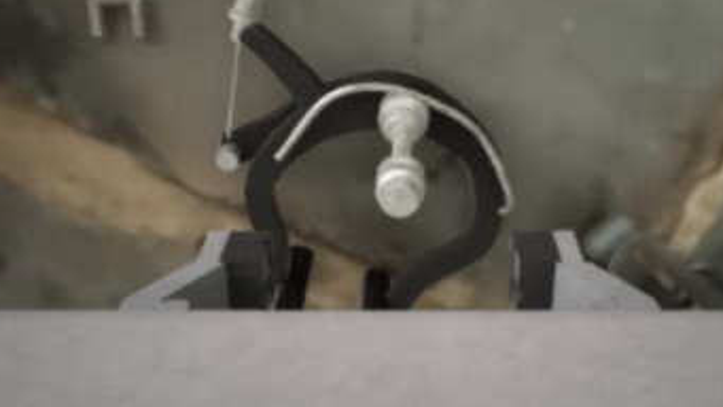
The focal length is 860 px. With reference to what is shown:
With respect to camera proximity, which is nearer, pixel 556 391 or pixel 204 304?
pixel 556 391

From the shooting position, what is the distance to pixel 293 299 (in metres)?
0.323

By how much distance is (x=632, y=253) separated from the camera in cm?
33.3

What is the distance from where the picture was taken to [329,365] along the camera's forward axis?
144mm

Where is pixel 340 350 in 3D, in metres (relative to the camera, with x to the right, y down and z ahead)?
(-0.004, 0.025, 0.147)

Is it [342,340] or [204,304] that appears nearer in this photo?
[342,340]

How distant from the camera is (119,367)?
0.478ft

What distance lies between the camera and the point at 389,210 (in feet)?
0.784

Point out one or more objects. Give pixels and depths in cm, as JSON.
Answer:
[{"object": "black horseshoe-shaped clamp", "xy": [329, 107], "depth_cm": 29.6}]

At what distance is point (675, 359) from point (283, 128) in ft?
0.609

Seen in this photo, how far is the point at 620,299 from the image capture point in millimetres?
172

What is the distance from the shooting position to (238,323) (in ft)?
0.509

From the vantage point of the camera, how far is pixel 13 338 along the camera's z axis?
0.154 m

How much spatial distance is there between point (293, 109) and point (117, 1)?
0.075 m

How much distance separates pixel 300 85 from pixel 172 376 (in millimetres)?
165

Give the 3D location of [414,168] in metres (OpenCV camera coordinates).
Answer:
(0.015, -0.010, 0.243)

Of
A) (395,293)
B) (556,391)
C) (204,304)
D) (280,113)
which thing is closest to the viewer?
(556,391)
